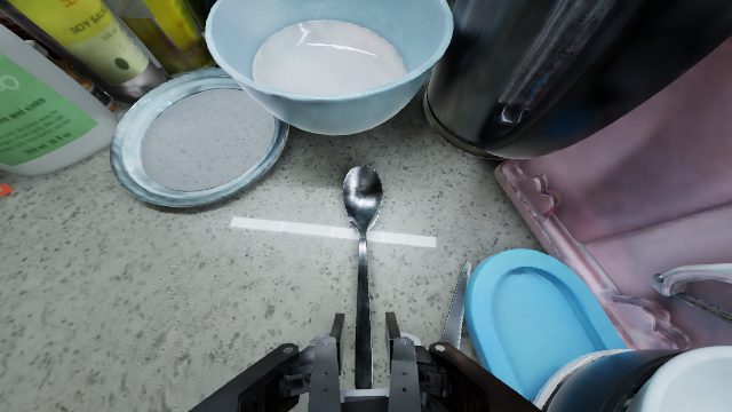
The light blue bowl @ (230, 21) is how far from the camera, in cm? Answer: 21.4
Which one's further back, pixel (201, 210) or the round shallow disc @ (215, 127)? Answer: round shallow disc @ (215, 127)
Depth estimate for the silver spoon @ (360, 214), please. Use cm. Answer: 22.0
